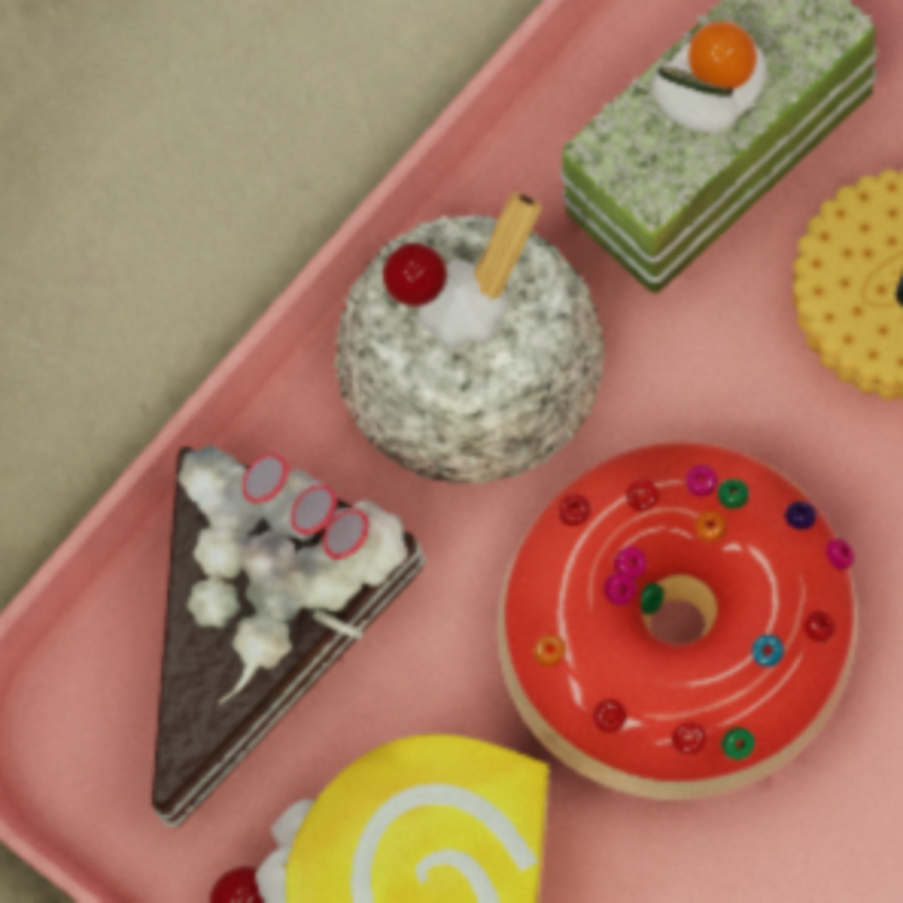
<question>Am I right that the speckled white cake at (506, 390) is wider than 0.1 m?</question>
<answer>No</answer>
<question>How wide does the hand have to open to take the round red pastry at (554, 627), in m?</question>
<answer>0.07 m</answer>
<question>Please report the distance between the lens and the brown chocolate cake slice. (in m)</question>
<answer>1.21 m</answer>
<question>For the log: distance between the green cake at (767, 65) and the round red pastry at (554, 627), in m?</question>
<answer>0.12 m</answer>
